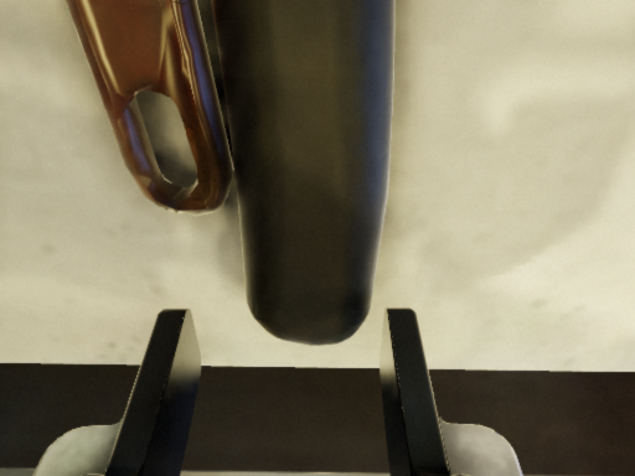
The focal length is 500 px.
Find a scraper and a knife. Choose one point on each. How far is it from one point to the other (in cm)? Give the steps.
Scraper: pixel (142, 47), depth ≈ 8.3 cm
Knife: pixel (329, 78), depth ≈ 7.7 cm
Offset in the image plane ≈ 3.2 cm
Depth offset = 8.3 − 7.7 = 0.6 cm
Straight-line distance = √(offset in the image plane² + depth offset²) = √(3.2² + 0.6²) = 3.3 cm
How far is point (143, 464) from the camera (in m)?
0.082
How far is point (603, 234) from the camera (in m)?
0.117
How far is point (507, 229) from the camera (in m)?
0.116
